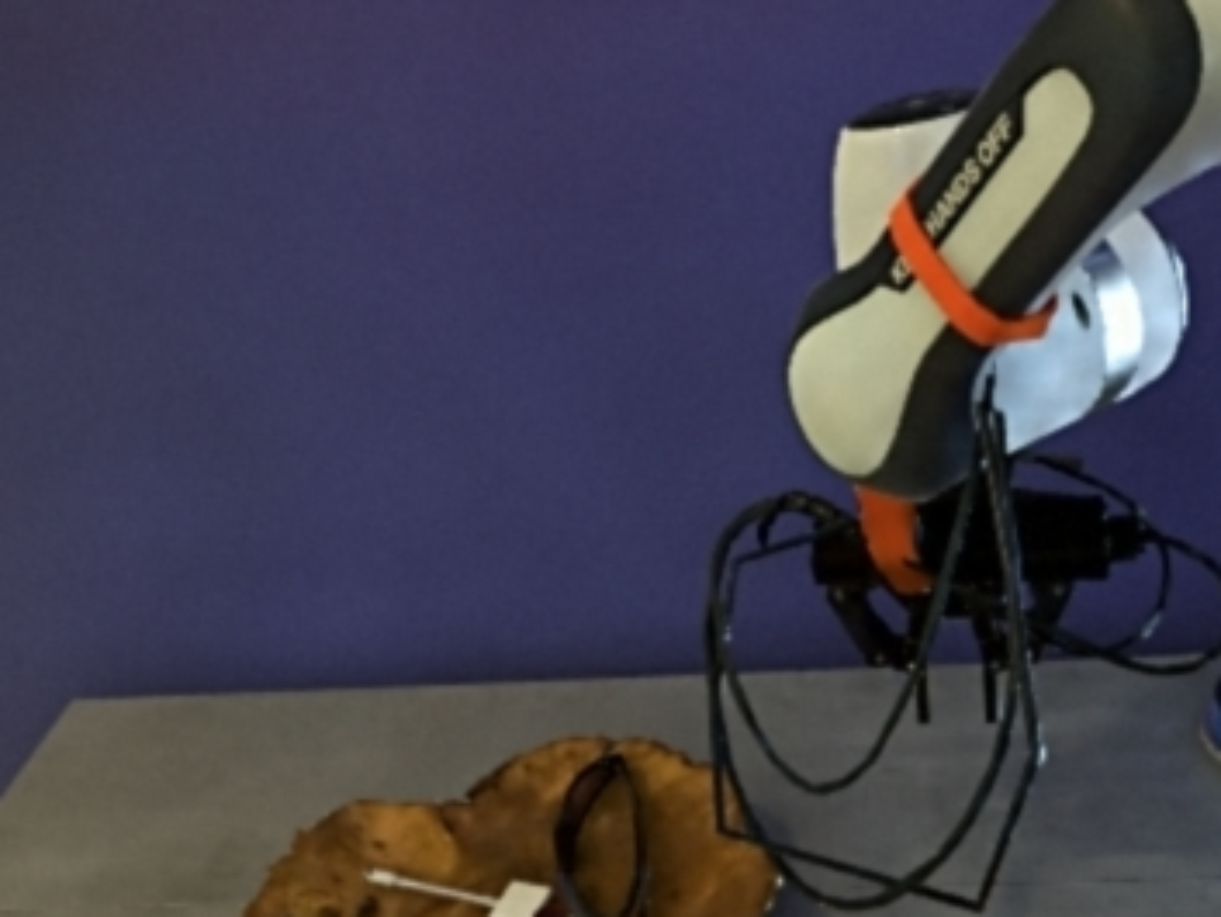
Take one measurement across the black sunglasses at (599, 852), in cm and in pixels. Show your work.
Real size ≈ 5.8 cm
Edge pixels: (553, 852), (646, 852)
Size in pixels = 646 - 553 = 93 px
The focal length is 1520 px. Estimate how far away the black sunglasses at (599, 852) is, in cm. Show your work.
Distance from the camera = focal length × real size / size in pixels = 1520 × 5.8 / 93 = 94.8 cm
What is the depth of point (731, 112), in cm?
90.3
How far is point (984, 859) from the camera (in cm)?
93.7
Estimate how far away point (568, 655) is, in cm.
113.5
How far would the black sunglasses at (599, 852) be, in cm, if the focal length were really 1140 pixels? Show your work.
Distance from the camera = focal length × real size / size in pixels = 1140 × 5.8 / 93 = 71.1 cm
